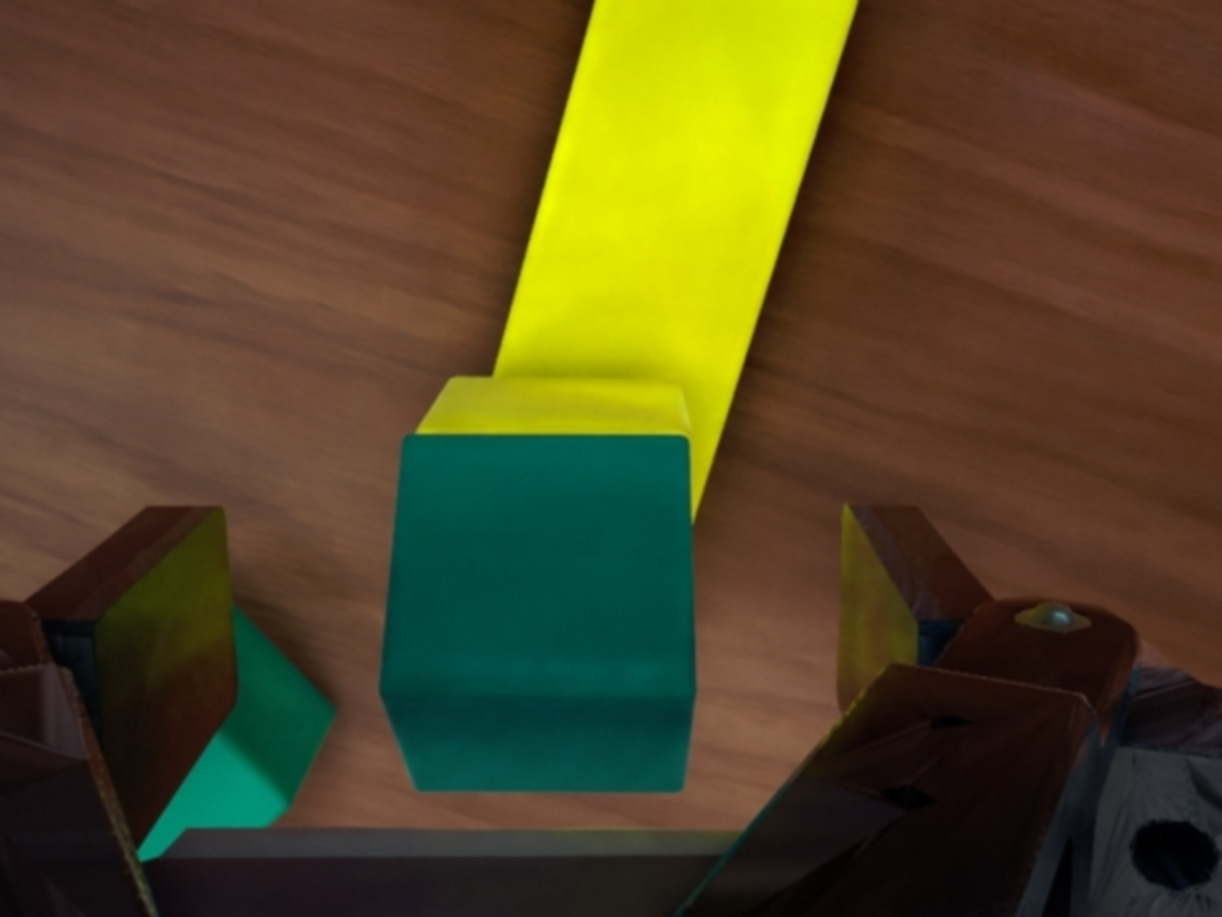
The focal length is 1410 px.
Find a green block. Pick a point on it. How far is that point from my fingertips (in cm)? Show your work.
Where the fingertips would meet: pixel (541, 580), depth ≈ 14.9 cm
Green block: pixel (579, 643), depth ≈ 13.1 cm
Forward = object depth - fingertip depth = 13.1 - 14.9 = -1.8 cm
Right of the fingertips ≈ 0.4 cm
Down from the fingertips ≈ 0.4 cm
Distance = √(forward² + right² + down²) = √((-1.8)² + 0.4² + 0.4²) = 1.9 cm
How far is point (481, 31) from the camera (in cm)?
17.8
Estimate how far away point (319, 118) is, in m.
0.181
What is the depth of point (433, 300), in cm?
18.6
